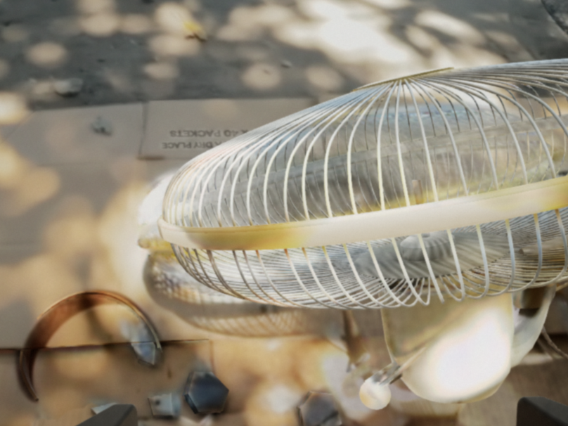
Estimate the distance between the camera and the fan grille at column 448, row 298. (in inches) Digits only.

18.6

How far back from the lens is the dark polygonal chunk at column 196, row 389, in inches? Digits only.

22.4

Seen from the camera, which is farther off, the spot at column 43, row 301 or the spot at column 554, row 409?

spot at column 43, row 301

In this image, which is closer: the spot at column 269, row 301 or the thin curved strip at column 146, row 320?

spot at column 269, row 301

Distance from camera to the spot at column 566, row 341: does it exceed 14 inches? True or false?

True

I need to know: is the spot at column 281, row 302 over 7 inches from the camera? True or false?

True

Measure how far the dark polygonal chunk at column 196, row 389 and the thin curved strip at column 146, row 320 are from each other. (in inches) Digits only.

3.9

